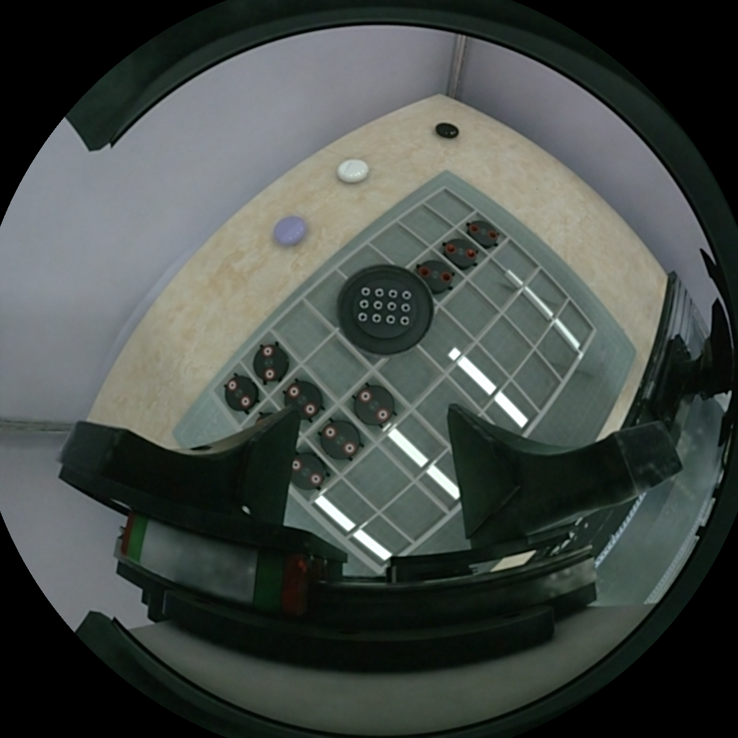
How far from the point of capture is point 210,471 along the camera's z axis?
66 mm

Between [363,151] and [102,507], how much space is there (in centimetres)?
83.3

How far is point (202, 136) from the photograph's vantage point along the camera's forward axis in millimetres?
231

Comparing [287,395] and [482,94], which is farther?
[482,94]

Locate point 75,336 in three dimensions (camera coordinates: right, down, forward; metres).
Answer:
(-0.493, -0.055, 0.264)

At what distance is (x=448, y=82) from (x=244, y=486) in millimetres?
879

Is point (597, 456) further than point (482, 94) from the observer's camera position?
No

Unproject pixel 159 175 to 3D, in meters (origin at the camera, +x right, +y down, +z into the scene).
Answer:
(-0.291, -0.268, 0.229)

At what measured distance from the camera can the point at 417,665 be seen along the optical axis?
0.015 metres

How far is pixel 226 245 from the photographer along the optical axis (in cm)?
36.3

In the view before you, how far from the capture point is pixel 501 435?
0.089m

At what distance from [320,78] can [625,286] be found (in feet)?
2.108

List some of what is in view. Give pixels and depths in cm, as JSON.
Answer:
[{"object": "round black dish", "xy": [431, 307], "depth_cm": 29.5}, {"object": "dark grey disc", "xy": [341, 442], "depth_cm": 29.4}]

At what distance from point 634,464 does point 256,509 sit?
11.1 centimetres

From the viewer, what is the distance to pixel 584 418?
0.976ft

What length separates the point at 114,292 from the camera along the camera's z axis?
29.5cm

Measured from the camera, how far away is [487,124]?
1.288 ft

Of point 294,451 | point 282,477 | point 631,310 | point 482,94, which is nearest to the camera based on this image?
point 282,477
